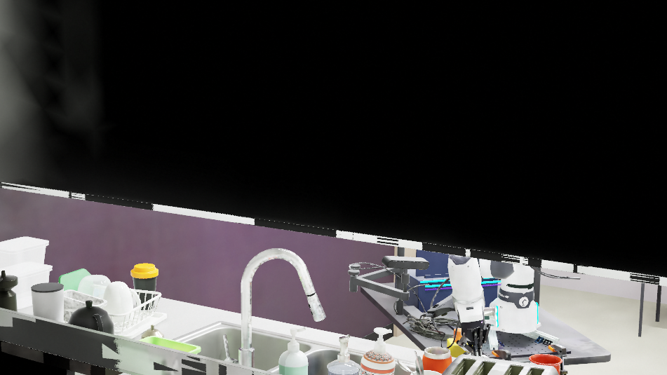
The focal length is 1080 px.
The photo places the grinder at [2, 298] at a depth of 350cm.
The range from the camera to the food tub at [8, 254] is 368cm.
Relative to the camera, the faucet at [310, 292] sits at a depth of 305cm.
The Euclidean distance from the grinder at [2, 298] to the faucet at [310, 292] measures 112cm.
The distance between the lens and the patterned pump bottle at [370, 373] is 271cm.
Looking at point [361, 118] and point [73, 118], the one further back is point [73, 118].
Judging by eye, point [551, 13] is 229cm from the camera.
